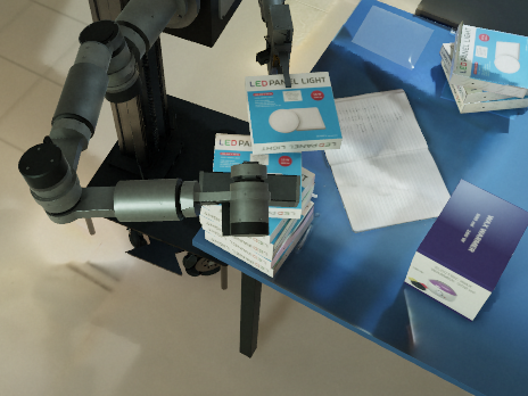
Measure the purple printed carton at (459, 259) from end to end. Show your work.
Actual size ≈ 25.0 cm
Edge pixels: (437, 302), (494, 195)
Apparent size = sqrt((494 - 437)^2 + (302 - 195)^2) = 121 px
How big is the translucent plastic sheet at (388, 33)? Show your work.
Actual size ≈ 18.7 cm
Edge pixels: (363, 21), (423, 50)
Apparent size = sqrt((423 - 363)^2 + (50 - 21)^2) = 67 px
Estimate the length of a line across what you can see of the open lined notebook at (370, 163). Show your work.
Actual size ≈ 25.0 cm
Edge pixels: (333, 177), (426, 143)
Apparent size = sqrt((426 - 333)^2 + (177 - 143)^2) = 99 px
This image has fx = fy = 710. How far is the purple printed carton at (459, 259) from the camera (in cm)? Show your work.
Depth = focal length * actual size / apparent size = 710 * 25.0 / 121 = 146.7 cm
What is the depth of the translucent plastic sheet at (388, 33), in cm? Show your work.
Depth = focal length * actual size / apparent size = 710 * 18.7 / 67 = 198.2 cm
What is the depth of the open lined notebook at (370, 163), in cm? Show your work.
Depth = focal length * actual size / apparent size = 710 * 25.0 / 99 = 179.3 cm
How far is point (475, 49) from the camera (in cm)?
176.2
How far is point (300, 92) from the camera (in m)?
1.47
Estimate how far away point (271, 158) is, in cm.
144.0
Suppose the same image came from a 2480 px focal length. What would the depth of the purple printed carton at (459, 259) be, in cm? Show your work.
Depth = focal length * actual size / apparent size = 2480 * 25.0 / 121 = 512.4 cm
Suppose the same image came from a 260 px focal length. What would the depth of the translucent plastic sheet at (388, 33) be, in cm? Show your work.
Depth = focal length * actual size / apparent size = 260 * 18.7 / 67 = 72.6 cm
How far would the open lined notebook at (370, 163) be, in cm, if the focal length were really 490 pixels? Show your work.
Depth = focal length * actual size / apparent size = 490 * 25.0 / 99 = 123.7 cm
